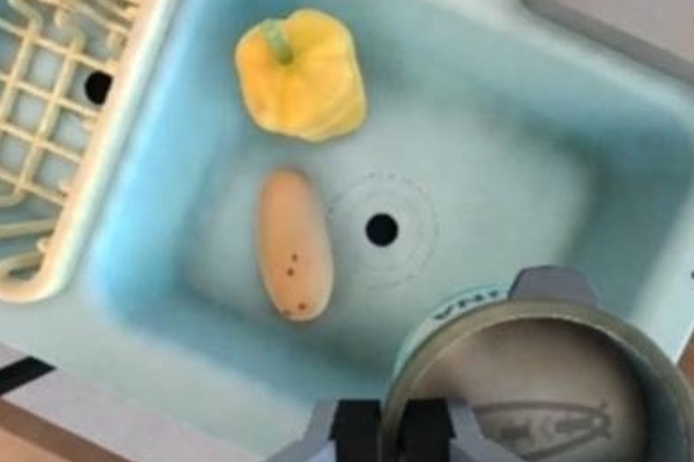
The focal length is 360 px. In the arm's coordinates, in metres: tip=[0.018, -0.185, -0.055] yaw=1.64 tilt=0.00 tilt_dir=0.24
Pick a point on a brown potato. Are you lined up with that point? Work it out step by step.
Brown potato: at (288, 270)
Spot straight below the gripper: (392, 395)
Offset right in the image ≈ -0.046 m
Offset up in the image ≈ 0.024 m
Image right, in the arm's axes = (cos(yaw), sin(yaw)) = (cos(1.64), sin(1.64)) = (-0.069, 0.998)
Image up, in the arm's axes = (-sin(yaw), cos(yaw)) = (-0.998, -0.069)
Move = offset right × image right + offset up × image up = -0.046 × (-0.069, 0.998) + 0.024 × (-0.998, -0.069) = (-0.021, -0.048) m
New position = tip + move = (0.018, -0.185) + (-0.021, -0.048) = (-0.003, -0.233) m
Distance to move = √((-0.021)² + (-0.048)²) = 0.052 m
Lined up (within 0.02 m)? 0.052 ≥ 0.02, so no
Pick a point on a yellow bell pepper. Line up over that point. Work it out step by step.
Yellow bell pepper: at (304, 99)
Spot straight below the gripper: (392, 395)
Offset right in the image ≈ -0.030 m
Offset up in the image ≈ 0.095 m
Image right, in the arm's axes = (cos(yaw), sin(yaw)) = (cos(1.64), sin(1.64)) = (-0.069, 0.998)
Image up, in the arm's axes = (-sin(yaw), cos(yaw)) = (-0.998, -0.069)
Move = offset right × image right + offset up × image up = -0.030 × (-0.069, 0.998) + 0.095 × (-0.998, -0.069) = (-0.093, -0.036) m
New position = tip + move = (0.018, -0.185) + (-0.093, -0.036) = (-0.075, -0.221) m
Distance to move = √((-0.093)² + (-0.036)²) = 0.100 m
Lined up already (within 0.02 m)? 0.100 ≥ 0.02, so no
